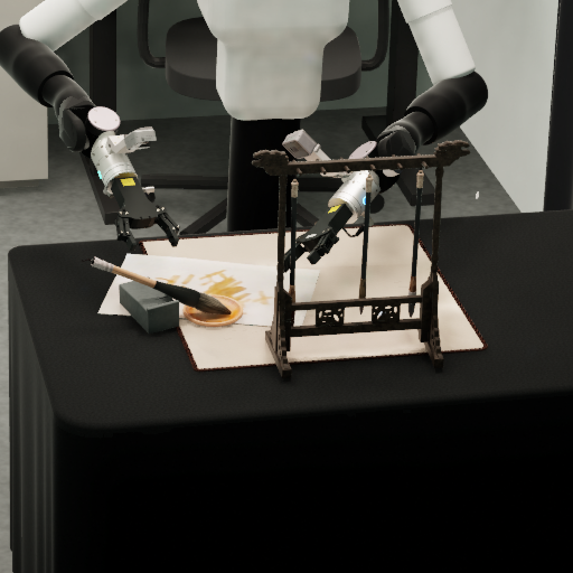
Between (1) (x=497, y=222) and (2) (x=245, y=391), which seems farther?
(1) (x=497, y=222)

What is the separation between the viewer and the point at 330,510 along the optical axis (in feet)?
13.226

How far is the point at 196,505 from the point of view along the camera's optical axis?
156.39 inches

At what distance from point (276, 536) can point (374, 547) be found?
0.166 meters

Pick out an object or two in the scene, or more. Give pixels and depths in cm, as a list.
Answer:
- hanging brush [293,222]: 400.0 cm
- dark brown wooden brush rack [279,163]: 393.8 cm
- beige mat [229,353]: 410.6 cm
- grey block [159,309]: 415.1 cm

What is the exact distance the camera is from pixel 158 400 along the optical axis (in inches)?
155.84

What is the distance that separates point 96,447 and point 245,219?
94.5cm

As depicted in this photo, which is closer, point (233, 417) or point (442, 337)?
point (233, 417)

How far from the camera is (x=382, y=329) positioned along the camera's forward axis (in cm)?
410.0

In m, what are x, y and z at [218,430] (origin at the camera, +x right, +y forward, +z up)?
(-0.106, 3.923, -0.225)

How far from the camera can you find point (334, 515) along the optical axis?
403.7 cm

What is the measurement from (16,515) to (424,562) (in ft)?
2.785

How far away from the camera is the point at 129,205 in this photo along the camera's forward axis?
4.238m

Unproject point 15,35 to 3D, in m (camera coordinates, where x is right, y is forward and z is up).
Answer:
(-0.493, 4.546, 0.456)

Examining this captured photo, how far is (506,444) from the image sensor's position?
13.291 ft

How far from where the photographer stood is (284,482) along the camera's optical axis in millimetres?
3991

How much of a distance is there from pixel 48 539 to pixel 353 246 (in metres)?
0.810

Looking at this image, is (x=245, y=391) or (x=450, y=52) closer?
(x=245, y=391)
